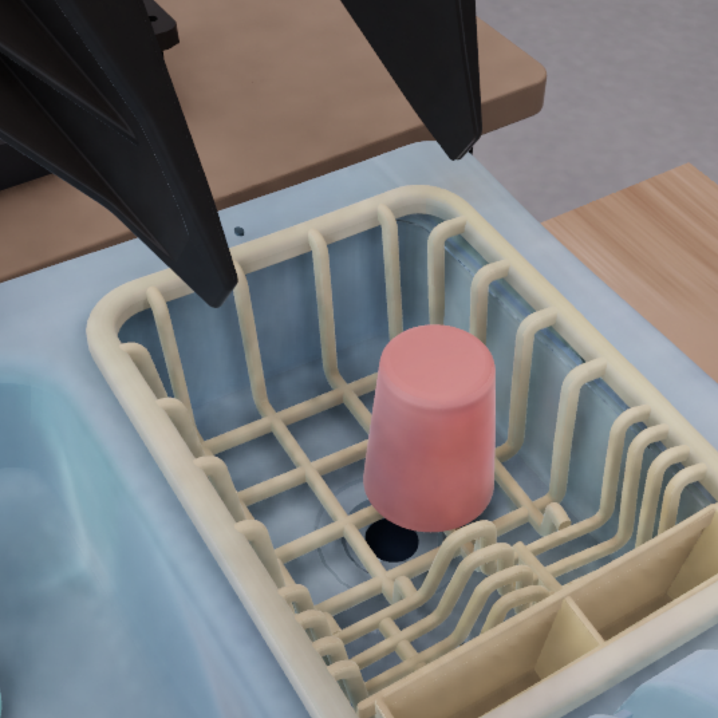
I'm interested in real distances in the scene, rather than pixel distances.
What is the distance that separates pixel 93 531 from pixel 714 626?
0.602 ft

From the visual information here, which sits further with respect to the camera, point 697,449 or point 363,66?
point 363,66

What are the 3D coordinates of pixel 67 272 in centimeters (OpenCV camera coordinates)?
(-9.0, -2.6, 37.9)

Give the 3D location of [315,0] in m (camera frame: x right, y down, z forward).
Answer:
(-0.025, -0.213, 0.731)

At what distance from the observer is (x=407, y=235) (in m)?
0.407

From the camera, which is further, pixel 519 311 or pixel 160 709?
pixel 519 311

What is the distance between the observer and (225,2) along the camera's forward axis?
0.729 meters

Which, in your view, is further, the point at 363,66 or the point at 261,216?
the point at 363,66

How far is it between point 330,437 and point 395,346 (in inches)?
2.74

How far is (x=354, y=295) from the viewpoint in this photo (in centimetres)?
41.9

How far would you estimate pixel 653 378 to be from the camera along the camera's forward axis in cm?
34.6

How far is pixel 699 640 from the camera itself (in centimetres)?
28.1

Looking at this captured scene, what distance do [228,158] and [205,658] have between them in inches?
14.35

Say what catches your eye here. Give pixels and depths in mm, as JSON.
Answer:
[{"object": "red cup", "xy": [433, 444], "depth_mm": 337}, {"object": "yellow dish rack", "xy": [701, 563], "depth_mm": 312}]

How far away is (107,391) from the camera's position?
1.123ft

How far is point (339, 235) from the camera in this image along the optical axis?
38.8 centimetres

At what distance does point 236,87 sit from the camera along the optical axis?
66.3cm

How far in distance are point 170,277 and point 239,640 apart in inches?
5.00
